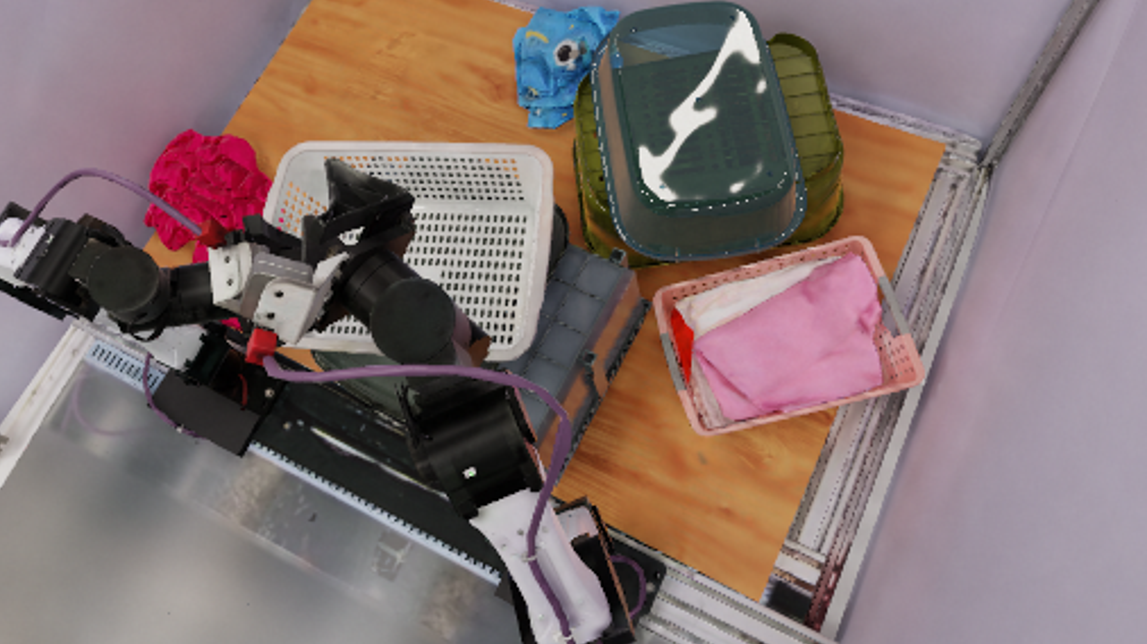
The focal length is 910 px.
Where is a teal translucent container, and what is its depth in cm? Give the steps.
Position in the image: (656, 109)
Endpoints: (672, 4), (718, 257)
Span in pixels = sqrt((718 - 672)^2 + (257 - 4)^2) = 257 px
Real span: about 34.3 cm
Distance = focal length * real span / span in pixels = 910 * 34.3 / 257 = 121.5 cm
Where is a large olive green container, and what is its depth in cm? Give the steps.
Position in the image: (801, 66)
Endpoints: (803, 38), (808, 244)
Span in pixels = sqrt((808 - 803)^2 + (244 - 38)^2) = 206 px
Real span: about 28.9 cm
Distance = focal length * real span / span in pixels = 910 * 28.9 / 206 = 127.7 cm
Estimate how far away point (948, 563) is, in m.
0.713
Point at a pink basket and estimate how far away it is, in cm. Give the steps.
Position in the image: (864, 250)
Endpoints: (669, 369), (899, 307)
Span in pixels = sqrt((899 - 669)^2 + (369 - 307)^2) = 238 px
Real span: about 30.2 cm
Distance = focal length * real span / span in pixels = 910 * 30.2 / 238 = 115.5 cm
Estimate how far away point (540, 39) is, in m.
1.505
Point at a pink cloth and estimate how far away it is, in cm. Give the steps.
Position in the image: (805, 368)
Endpoints: (714, 394), (881, 310)
Span in pixels = sqrt((881 - 714)^2 + (394 - 310)^2) = 187 px
Real span: about 24.1 cm
Distance = focal length * real span / span in pixels = 910 * 24.1 / 187 = 117.3 cm
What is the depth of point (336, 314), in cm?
69.4
